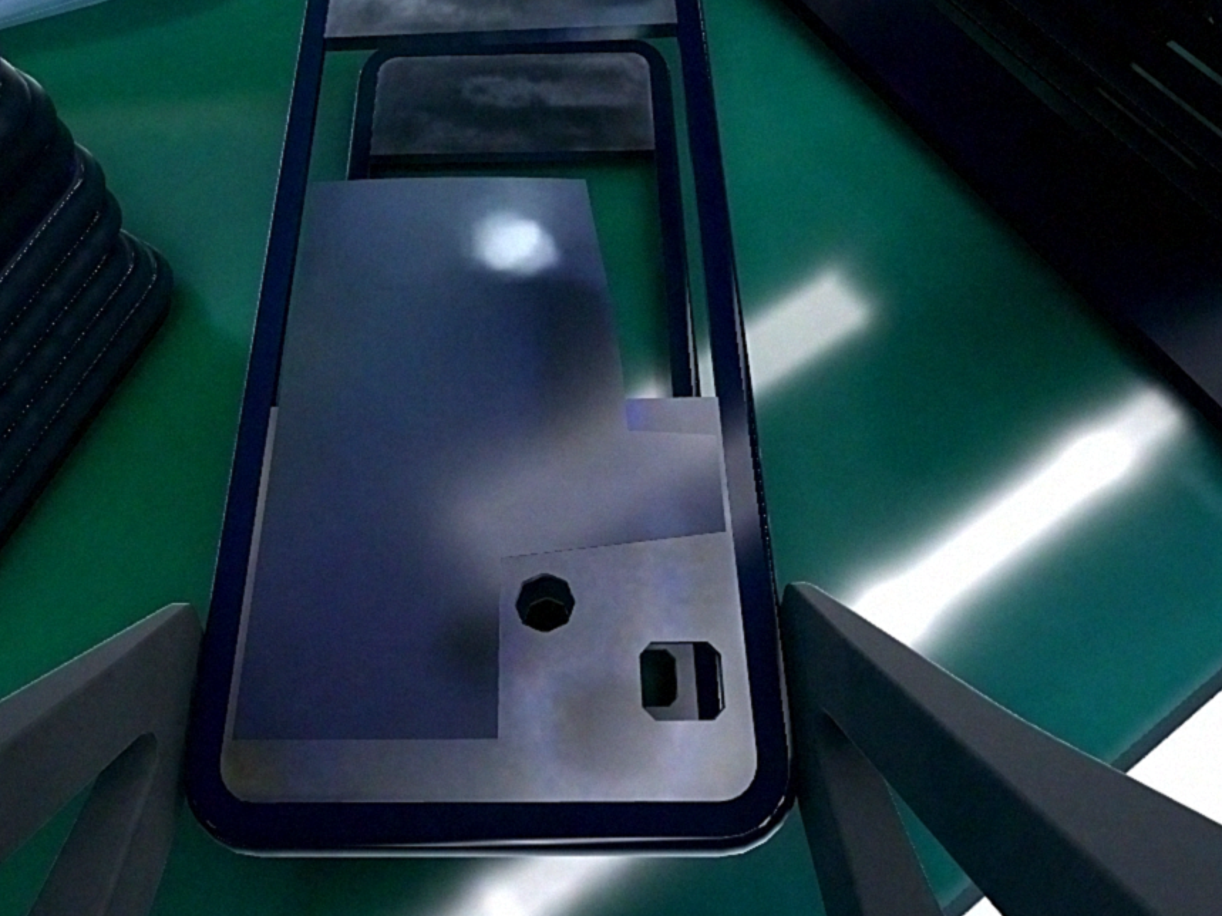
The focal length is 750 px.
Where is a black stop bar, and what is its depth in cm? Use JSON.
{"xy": [1205, 347], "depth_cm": 13.7}
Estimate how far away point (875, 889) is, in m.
0.07
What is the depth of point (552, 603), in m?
0.13
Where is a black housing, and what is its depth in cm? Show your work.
Pixel: (391, 494)
Edge pixels: (246, 378), (751, 378)
Size in pixels = 751 - 246 = 505 px
Physical size ≈ 7.0 cm
Distance = focal length × physical size / size in pixels = 750 × 7.0 / 505 = 10.4 cm
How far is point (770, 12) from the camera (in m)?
0.18
